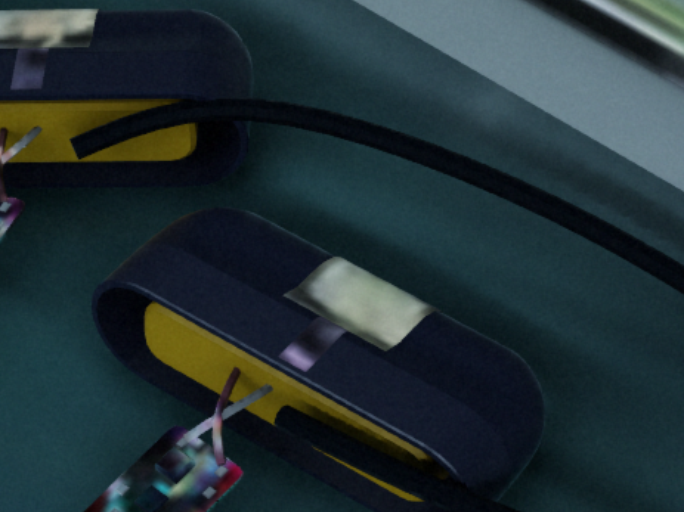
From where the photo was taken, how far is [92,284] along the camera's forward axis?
540mm

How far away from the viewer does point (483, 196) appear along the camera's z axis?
0.55 m

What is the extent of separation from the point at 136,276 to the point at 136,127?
43 millimetres

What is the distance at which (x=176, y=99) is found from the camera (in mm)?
538

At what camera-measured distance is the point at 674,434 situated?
512 millimetres

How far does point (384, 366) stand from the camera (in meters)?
0.49

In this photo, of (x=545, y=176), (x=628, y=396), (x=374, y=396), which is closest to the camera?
(x=374, y=396)

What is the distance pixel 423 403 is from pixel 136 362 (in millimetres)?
71

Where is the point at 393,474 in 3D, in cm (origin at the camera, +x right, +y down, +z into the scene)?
(1.0, 4.2, 47.6)

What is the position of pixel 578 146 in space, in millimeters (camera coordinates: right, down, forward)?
(54, -25, 558)

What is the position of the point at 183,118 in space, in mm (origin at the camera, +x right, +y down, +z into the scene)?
(-34, -30, 532)

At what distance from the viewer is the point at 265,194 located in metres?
0.55

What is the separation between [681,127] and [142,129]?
4.62 inches

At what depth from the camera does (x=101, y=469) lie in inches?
20.16

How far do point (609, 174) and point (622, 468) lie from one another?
77 millimetres

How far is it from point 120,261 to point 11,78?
0.05 m

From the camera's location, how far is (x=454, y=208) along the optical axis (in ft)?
1.80

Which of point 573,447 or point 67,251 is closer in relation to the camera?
point 573,447

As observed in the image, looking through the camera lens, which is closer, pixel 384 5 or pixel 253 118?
pixel 253 118

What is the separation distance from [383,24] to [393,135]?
0.208 ft

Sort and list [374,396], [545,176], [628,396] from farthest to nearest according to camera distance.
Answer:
[545,176], [628,396], [374,396]

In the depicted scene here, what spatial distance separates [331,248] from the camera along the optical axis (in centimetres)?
54.3

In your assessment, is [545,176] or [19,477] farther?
[545,176]
